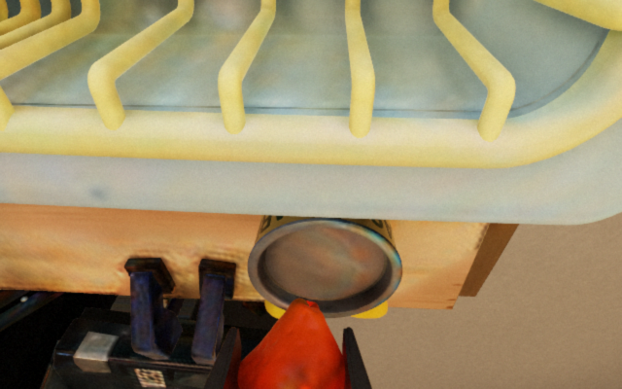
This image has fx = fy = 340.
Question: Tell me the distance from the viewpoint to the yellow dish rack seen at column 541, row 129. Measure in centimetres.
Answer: 6.3cm

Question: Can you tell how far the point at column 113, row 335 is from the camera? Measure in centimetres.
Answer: 46.0cm

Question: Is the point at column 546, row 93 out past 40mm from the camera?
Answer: yes

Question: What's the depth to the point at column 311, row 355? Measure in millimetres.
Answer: 109mm

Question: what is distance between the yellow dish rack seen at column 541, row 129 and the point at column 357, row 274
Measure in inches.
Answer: 4.2in

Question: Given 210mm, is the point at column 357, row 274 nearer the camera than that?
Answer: yes

